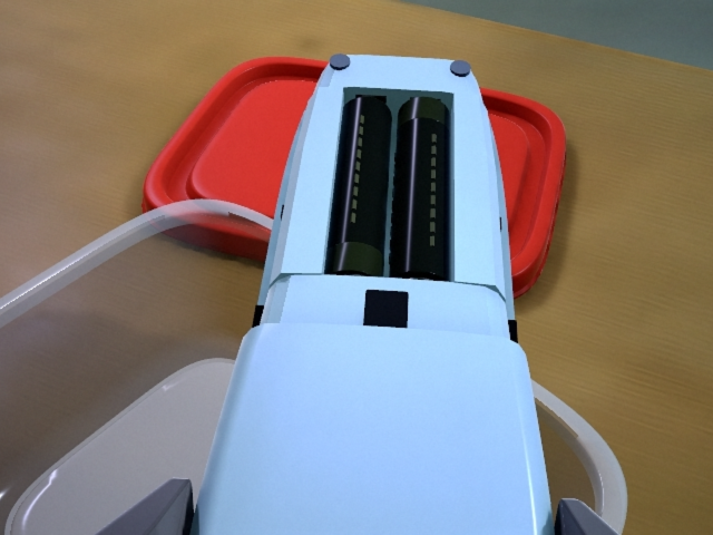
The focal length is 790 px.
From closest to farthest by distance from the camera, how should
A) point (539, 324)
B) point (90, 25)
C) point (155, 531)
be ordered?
point (155, 531) → point (539, 324) → point (90, 25)

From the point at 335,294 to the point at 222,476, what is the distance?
0.108 ft

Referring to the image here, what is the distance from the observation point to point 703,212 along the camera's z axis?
29.6cm

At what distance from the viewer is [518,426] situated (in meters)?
0.112

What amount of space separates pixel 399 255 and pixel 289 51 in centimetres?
26.9

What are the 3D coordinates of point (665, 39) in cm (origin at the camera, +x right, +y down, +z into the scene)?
(50.5, -37.2, 127.7)

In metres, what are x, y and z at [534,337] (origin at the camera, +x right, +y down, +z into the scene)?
(0.057, 0.022, 0.253)

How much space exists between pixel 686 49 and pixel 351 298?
129.8cm

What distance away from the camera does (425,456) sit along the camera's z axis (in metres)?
0.109

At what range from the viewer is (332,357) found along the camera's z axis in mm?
117

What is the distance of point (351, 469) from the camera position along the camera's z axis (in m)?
0.108

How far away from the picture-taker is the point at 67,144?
0.325 m

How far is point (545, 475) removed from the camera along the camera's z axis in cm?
11.2

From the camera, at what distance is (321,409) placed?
113 millimetres

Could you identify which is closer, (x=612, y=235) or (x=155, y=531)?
(x=155, y=531)

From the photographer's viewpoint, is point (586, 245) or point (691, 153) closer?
point (586, 245)

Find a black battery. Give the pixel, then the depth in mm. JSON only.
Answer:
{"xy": [361, 177], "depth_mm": 140}

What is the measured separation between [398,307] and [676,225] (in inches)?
7.98
